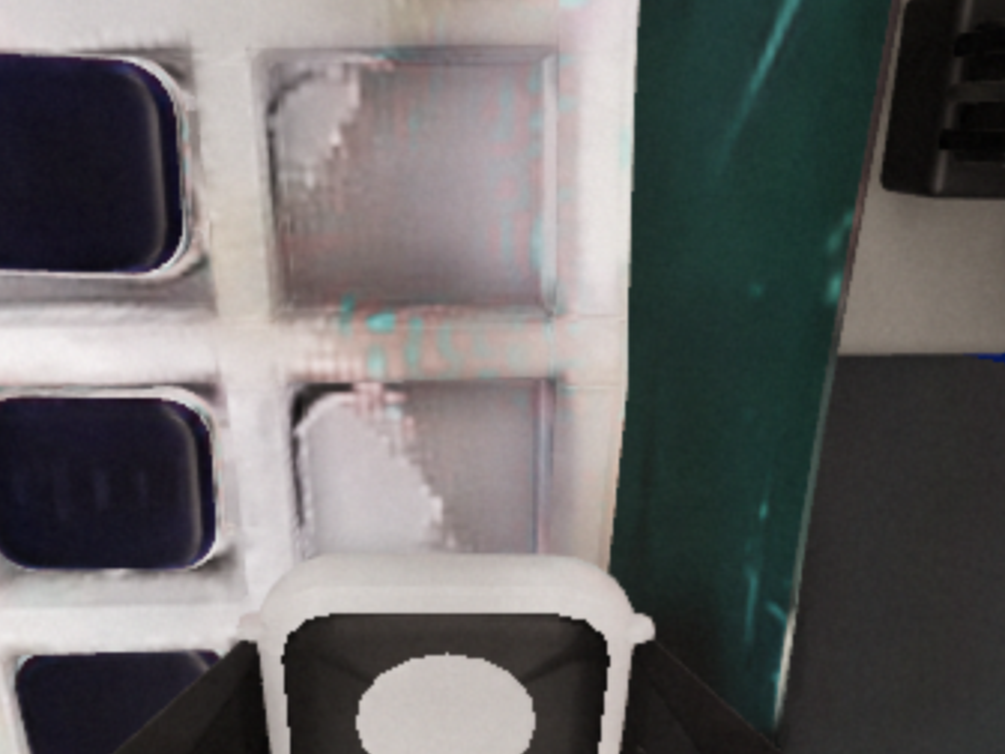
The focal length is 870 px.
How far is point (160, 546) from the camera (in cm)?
16.9
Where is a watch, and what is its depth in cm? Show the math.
Location: (509, 683)
Edge pixels: (263, 689), (627, 689)
Apparent size = 627 - 263 = 364 px
True size ≈ 4.3 cm
Depth = focal length · true size / apparent size = 870 · 4.3 / 364 = 10.3 cm
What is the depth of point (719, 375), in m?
0.223
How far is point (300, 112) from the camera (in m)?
0.154
